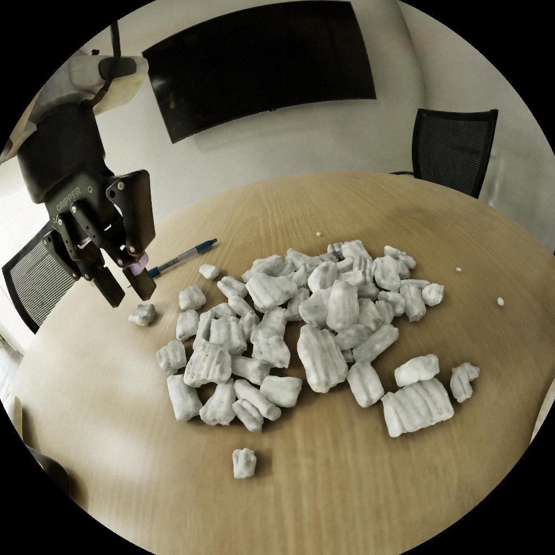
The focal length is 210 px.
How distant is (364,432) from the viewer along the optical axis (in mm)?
71

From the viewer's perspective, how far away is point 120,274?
0.291m

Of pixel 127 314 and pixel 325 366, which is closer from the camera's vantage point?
pixel 325 366

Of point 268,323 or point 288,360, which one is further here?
point 268,323

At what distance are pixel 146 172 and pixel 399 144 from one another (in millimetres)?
1583

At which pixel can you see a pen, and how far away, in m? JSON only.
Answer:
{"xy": [185, 255], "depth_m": 0.247}

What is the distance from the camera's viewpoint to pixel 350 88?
76.8cm

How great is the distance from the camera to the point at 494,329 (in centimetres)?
8.1

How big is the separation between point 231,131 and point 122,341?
50.87 inches

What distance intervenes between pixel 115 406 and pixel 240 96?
128.5 cm

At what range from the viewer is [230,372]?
102 millimetres

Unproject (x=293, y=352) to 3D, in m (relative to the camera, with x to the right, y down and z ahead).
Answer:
(0.009, 0.044, 0.118)

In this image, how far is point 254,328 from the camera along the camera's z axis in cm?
12.9

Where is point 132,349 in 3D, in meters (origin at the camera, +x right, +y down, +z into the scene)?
(-0.127, 0.063, 0.145)

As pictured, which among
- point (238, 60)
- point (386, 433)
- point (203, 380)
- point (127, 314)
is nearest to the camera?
point (386, 433)

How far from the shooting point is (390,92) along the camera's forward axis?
33.15 inches

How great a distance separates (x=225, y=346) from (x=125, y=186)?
0.119m

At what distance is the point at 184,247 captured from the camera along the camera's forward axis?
0.292 meters
